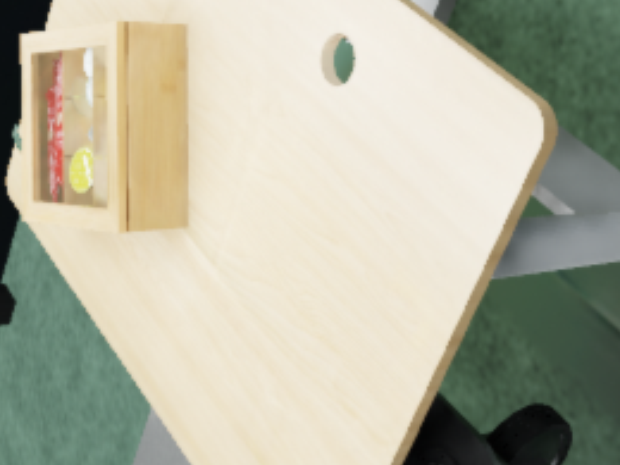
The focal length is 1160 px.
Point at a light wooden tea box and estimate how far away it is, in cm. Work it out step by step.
Position in the image: (91, 75)
Endpoints: (104, 21), (104, 230)
Apparent size = 230 − 21 = 209 px
Real size ≈ 22.9 cm
Depth = focal length × real size ÷ apparent size = 1160 × 22.9 ÷ 209 = 127.1 cm
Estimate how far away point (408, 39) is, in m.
1.04
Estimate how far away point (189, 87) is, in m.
1.31
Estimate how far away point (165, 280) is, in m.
1.35
